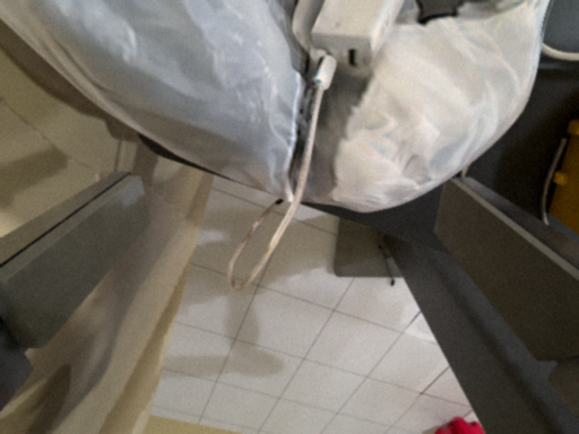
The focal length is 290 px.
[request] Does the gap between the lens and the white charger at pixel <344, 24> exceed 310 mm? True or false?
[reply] false
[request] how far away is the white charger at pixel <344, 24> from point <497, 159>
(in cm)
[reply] 15.7 cm
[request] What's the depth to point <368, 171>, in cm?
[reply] 12.9 cm
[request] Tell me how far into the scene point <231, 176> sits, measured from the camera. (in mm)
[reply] 128 mm
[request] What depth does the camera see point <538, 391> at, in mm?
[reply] 417 mm
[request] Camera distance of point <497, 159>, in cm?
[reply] 21.1 cm
